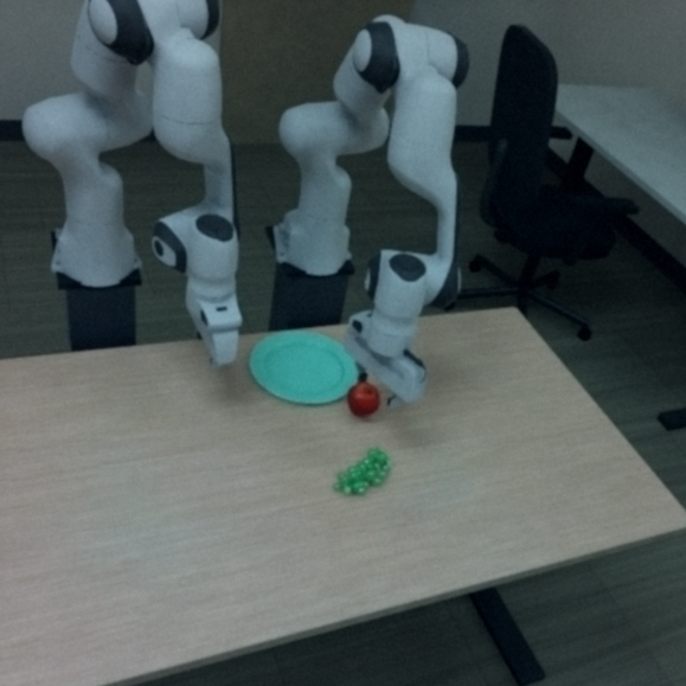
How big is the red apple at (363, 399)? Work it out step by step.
Physical span ≈ 7.5 cm
Endpoints: (356, 383), (371, 415)
Span in the image = √((371 − 356)² + (415 − 383)²) = 35 px
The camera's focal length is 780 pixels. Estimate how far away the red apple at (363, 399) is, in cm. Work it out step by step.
Depth = focal length × physical span ÷ span in the image = 780 × 7.5 ÷ 35 = 167.1 cm
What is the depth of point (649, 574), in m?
2.387
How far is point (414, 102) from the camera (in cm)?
132.1
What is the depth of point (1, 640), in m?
1.161
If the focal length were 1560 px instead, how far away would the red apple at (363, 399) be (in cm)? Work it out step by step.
Depth = focal length × physical span ÷ span in the image = 1560 × 7.5 ÷ 35 = 334.3 cm
